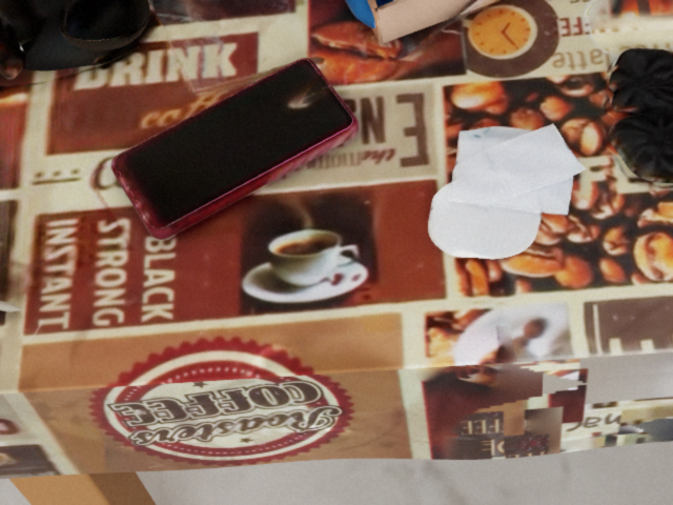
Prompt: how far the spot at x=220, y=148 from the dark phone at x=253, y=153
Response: 0.9 in

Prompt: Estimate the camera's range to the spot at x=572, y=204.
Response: 35.4 in

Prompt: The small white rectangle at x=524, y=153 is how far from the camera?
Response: 36.1 in

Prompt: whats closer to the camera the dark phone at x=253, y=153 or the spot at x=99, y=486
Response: The dark phone at x=253, y=153

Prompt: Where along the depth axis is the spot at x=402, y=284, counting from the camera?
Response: 34.8 in

